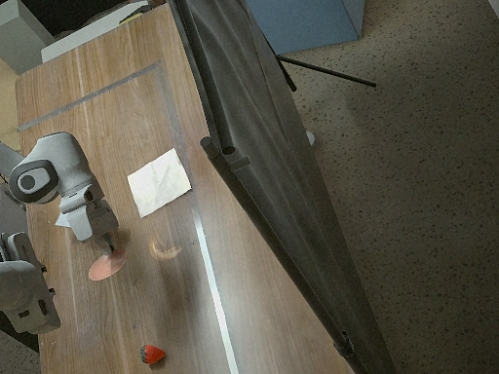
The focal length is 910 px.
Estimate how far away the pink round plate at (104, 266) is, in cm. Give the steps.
True size ≈ 9.9 cm
Opposite edges: (89, 277), (127, 252)
Apparent size = √((127 - 89)² + (277 - 252)²) = 45 px
Depth = focal length · true size / apparent size = 910 · 9.9 / 45 = 200.2 cm
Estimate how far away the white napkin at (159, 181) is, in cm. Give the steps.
True size ≈ 14.8 cm
Opposite edges: (133, 197), (183, 168)
Apparent size = √((183 - 133)² + (197 - 168)²) = 58 px
Depth = focal length · true size / apparent size = 910 · 14.8 / 58 = 232.2 cm
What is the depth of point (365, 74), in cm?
338.9
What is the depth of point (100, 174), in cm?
243.9
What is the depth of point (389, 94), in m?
3.300
